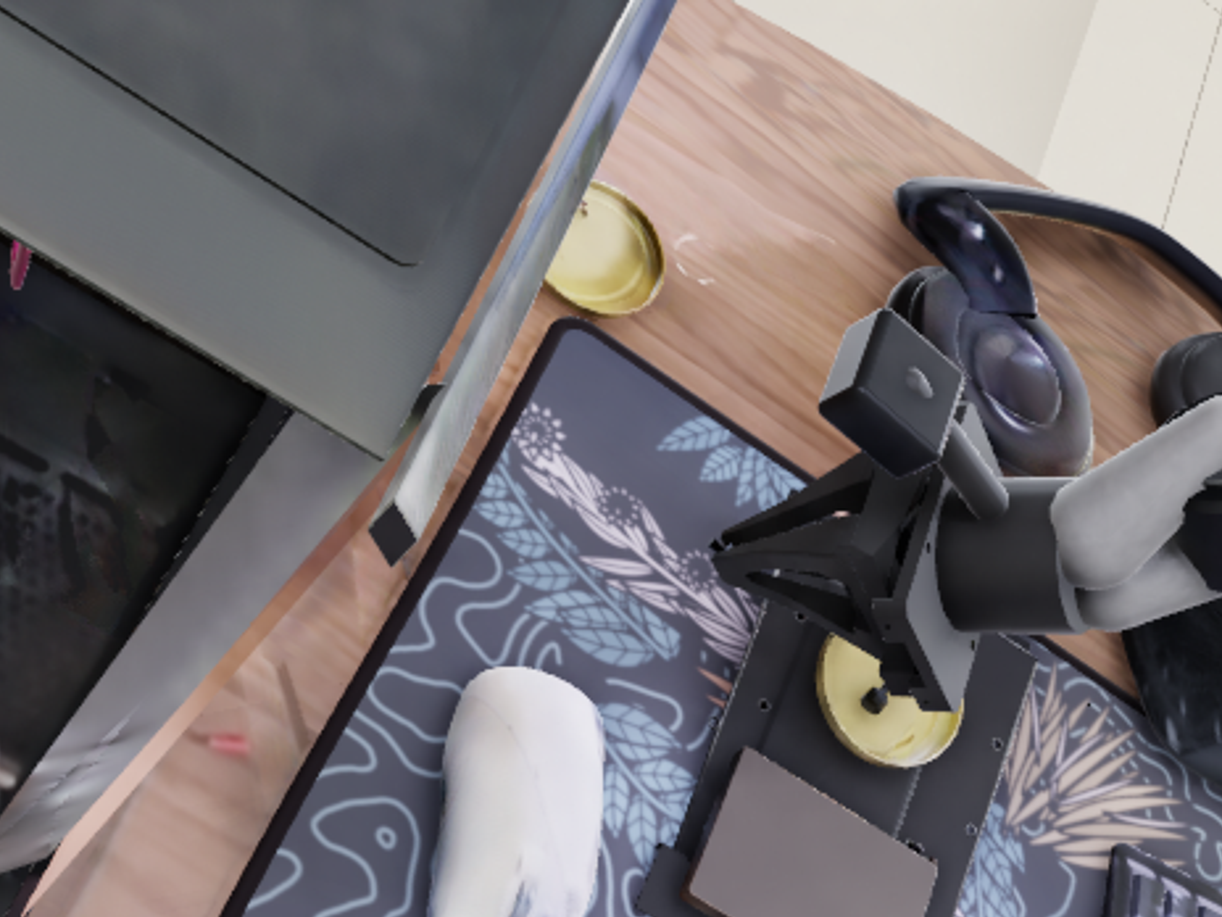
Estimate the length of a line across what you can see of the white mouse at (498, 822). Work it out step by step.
Physical size: about 5.9 cm
Edges: (440, 816), (599, 833)
Size in pixels = sqrt((599 - 440)^2 + (833 - 816)^2) = 160 px
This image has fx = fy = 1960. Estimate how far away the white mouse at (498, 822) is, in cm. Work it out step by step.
Depth = focal length * physical size / size in pixels = 1960 * 5.9 / 160 = 72.3 cm
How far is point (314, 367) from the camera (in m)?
0.34
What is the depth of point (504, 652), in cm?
77.3
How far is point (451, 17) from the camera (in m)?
0.38
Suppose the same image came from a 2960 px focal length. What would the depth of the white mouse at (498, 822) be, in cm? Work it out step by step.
Depth = focal length * physical size / size in pixels = 2960 * 5.9 / 160 = 109.2 cm
